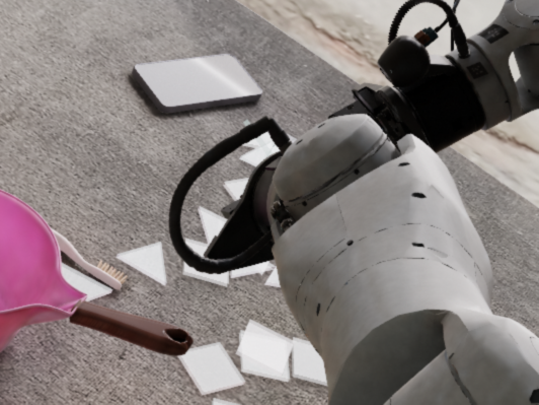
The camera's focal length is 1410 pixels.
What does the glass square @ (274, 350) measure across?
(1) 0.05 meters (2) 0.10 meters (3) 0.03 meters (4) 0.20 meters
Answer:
(1)
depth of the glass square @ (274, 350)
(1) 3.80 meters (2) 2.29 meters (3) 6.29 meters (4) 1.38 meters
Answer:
(4)
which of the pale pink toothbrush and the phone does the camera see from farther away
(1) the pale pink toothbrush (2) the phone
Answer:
(2)
